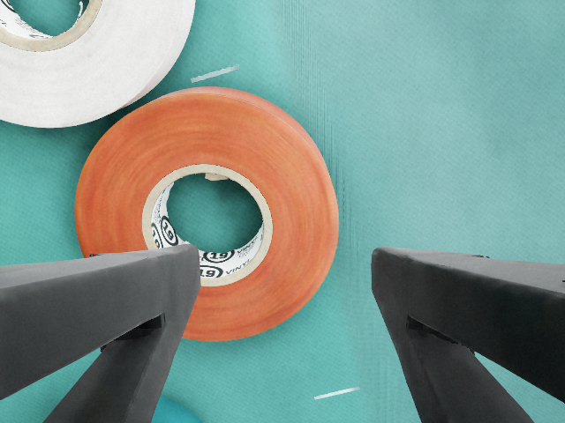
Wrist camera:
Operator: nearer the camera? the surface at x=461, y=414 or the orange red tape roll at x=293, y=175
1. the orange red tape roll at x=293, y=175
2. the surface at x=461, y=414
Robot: 2
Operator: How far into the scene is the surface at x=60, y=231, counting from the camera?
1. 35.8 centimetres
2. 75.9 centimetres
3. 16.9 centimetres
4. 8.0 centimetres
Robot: 3
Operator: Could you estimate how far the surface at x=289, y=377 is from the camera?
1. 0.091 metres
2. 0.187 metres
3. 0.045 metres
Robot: 2
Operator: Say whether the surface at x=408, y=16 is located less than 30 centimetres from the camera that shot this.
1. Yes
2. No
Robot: 1
